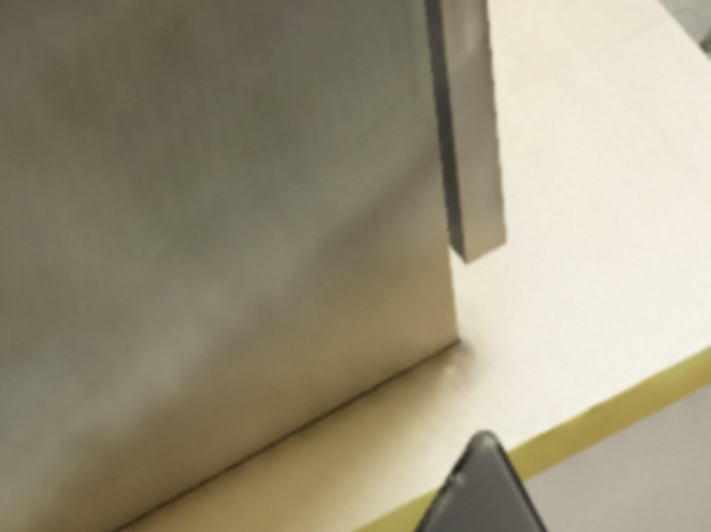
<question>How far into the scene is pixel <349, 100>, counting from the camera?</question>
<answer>42.5 inches</answer>
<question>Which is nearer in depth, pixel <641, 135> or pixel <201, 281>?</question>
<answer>Pixel <201, 281></answer>
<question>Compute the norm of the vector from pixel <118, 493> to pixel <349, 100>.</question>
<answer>7.8 inches</answer>
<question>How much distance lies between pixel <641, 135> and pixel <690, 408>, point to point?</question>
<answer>4.9 inches</answer>
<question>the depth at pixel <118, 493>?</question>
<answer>45.9 inches</answer>
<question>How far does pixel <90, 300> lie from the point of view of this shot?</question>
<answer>42.4 inches</answer>
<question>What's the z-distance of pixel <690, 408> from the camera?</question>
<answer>49.8 inches</answer>
